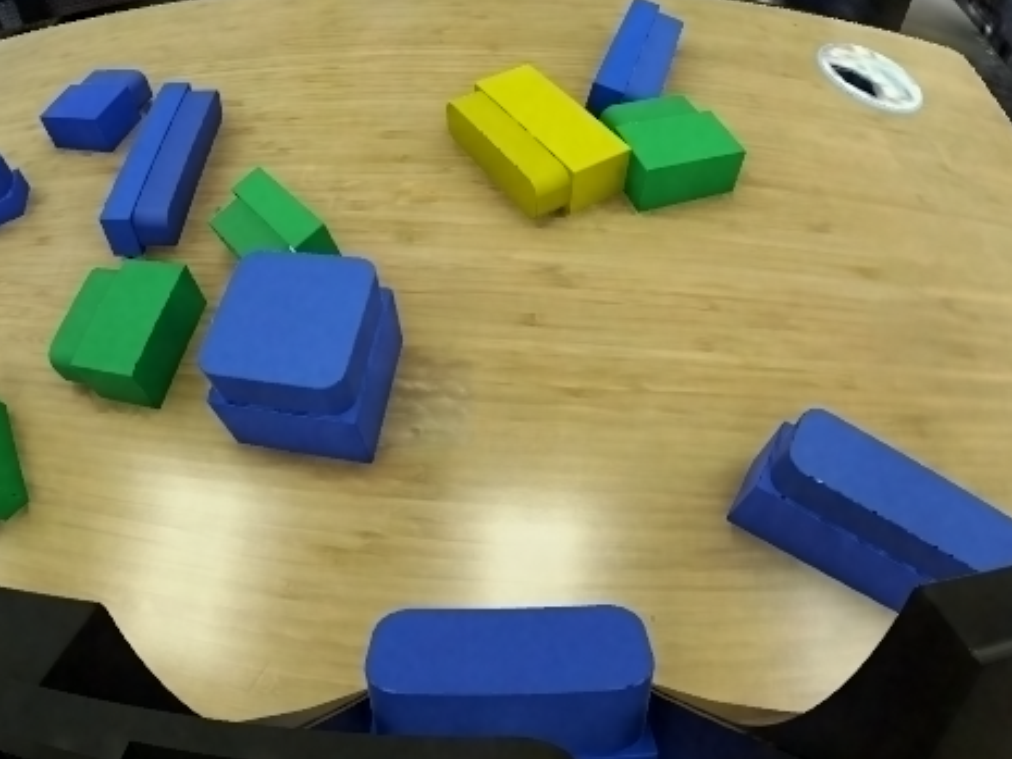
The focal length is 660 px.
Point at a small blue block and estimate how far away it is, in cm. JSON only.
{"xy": [88, 114], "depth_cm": 36.6}
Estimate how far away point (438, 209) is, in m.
0.348
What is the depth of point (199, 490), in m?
0.266
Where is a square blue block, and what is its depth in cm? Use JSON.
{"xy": [310, 349], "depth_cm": 23.2}
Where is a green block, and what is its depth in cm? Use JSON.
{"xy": [122, 307], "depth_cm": 27.9}
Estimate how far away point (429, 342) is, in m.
0.303
